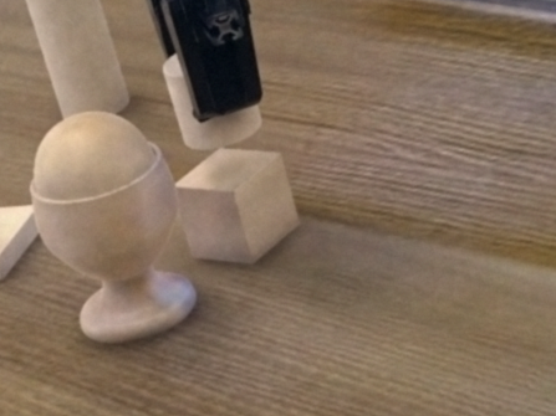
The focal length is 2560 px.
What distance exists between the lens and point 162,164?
0.872 metres

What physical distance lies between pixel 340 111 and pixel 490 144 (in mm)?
84

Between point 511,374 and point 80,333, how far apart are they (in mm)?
173

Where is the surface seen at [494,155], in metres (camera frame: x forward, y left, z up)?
(0.945, -0.080, 0.019)

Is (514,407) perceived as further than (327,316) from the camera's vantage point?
No

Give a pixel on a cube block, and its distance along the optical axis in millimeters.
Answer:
[249, 203], 909 millimeters

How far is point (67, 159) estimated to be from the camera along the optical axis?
85.7 centimetres

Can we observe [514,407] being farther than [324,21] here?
No

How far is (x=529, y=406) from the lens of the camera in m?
0.781

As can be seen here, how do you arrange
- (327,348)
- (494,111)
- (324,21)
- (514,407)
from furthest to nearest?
(324,21) > (494,111) > (327,348) > (514,407)

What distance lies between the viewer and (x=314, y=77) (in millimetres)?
1054

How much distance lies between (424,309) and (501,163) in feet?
0.343

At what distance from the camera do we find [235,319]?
879mm

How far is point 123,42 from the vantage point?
3.752ft

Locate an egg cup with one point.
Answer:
[96, 229]

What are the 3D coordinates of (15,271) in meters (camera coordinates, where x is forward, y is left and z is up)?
(0.958, 0.098, -0.024)

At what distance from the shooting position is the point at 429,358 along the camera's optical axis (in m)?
0.823

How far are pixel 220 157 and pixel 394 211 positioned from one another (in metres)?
0.066

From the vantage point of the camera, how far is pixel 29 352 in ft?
2.939
